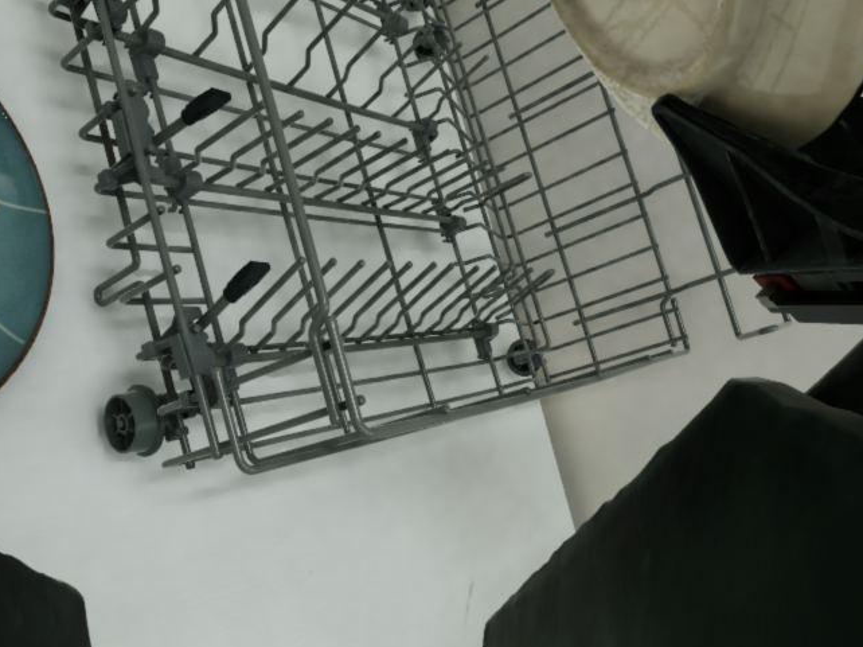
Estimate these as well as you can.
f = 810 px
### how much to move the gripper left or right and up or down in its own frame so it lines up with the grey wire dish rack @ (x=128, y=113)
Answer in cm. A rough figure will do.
left by 9 cm, up by 6 cm

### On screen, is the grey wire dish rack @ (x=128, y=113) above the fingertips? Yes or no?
yes

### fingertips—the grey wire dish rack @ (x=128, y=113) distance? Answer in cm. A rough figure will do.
33 cm

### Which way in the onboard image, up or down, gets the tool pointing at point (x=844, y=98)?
up

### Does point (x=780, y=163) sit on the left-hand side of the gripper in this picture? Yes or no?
no

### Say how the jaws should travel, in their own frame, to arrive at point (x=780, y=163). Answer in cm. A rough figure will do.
right by 17 cm, up by 4 cm, forward by 22 cm

